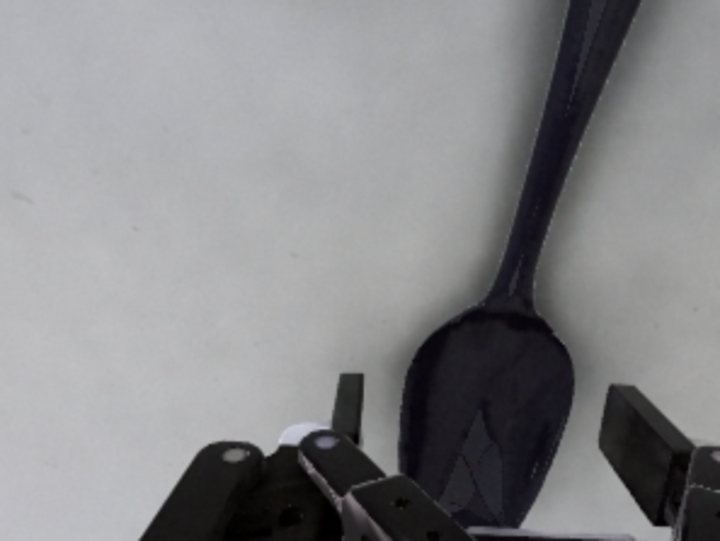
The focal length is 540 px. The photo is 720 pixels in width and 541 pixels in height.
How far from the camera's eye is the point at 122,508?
0.773 ft

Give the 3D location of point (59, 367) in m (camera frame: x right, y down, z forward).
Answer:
(-0.110, 0.036, 0.198)

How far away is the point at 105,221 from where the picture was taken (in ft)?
0.551

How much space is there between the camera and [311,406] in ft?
0.648

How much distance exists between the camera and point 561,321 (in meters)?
0.172

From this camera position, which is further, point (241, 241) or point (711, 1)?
point (241, 241)

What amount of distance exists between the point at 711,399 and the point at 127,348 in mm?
204

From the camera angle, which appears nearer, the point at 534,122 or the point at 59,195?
the point at 534,122

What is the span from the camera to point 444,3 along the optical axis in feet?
0.439

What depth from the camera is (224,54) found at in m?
0.143

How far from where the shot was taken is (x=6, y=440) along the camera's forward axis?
0.219 metres

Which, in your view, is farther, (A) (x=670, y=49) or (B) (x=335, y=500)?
(A) (x=670, y=49)

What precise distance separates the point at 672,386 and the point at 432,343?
87 millimetres

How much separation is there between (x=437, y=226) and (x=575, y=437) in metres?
0.100

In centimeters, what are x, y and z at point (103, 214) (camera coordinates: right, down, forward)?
(-7.7, -1.6, 16.7)

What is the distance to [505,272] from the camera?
0.154 meters

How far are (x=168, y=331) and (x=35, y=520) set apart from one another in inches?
5.55
